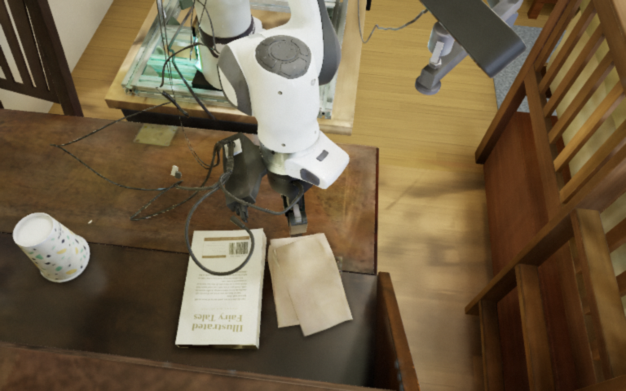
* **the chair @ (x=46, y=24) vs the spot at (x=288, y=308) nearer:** spot at (x=288, y=308)
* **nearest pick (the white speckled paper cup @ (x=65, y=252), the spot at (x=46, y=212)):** white speckled paper cup @ (x=65, y=252)
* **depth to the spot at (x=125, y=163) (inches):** 37.0
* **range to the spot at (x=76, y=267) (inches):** 30.1
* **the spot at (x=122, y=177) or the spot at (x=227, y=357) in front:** spot at (x=227, y=357)
